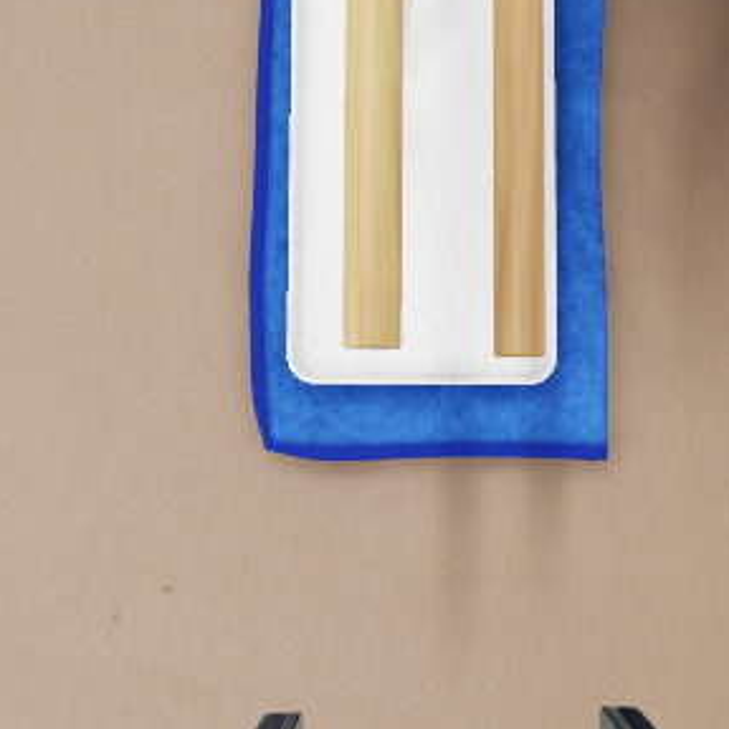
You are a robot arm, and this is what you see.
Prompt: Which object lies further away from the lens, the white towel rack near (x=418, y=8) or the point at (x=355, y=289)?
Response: The farther one is the white towel rack near (x=418, y=8).

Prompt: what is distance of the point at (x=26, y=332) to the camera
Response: The camera is 348 mm from the point at (x=26, y=332).

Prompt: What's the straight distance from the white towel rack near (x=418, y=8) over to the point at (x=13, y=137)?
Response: 176 mm or so.

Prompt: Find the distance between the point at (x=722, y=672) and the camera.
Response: Estimated at 325 mm.

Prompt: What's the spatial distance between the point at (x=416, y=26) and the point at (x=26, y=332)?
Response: Approximately 203 mm.

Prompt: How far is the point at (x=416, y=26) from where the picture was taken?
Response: Somewhere near 336 mm.

